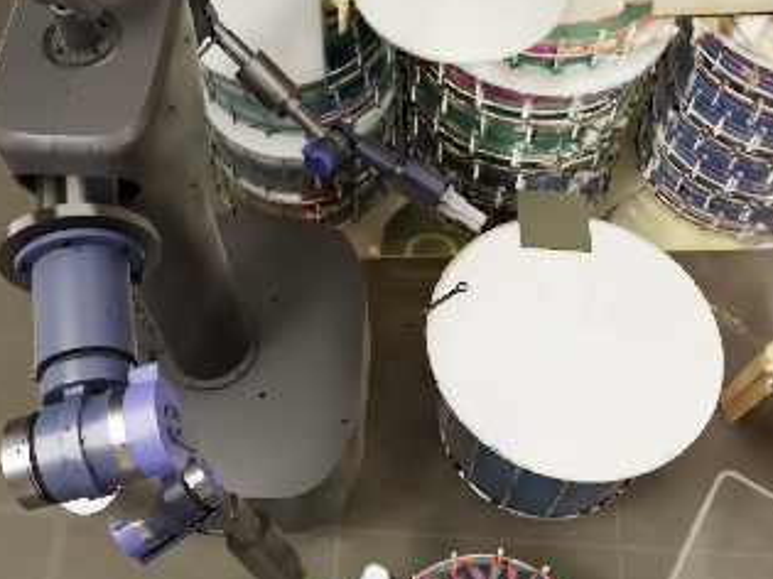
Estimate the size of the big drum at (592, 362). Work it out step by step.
True size ~ 53.5 cm
Edges: (439, 385), (720, 343)
Size in pixels = sqrt((720 - 439)**2 + (385 - 343)**2) = 284 px
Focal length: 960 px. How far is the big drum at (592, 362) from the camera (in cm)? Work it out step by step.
Distance = focal length * true size / size in pixels = 960 * 53.5 / 284 = 180.8 cm
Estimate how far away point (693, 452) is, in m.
2.154
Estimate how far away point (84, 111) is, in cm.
104.7
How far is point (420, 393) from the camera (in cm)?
223.0
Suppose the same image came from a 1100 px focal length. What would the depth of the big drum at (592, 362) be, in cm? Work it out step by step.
Distance = focal length * true size / size in pixels = 1100 * 53.5 / 284 = 207.2 cm
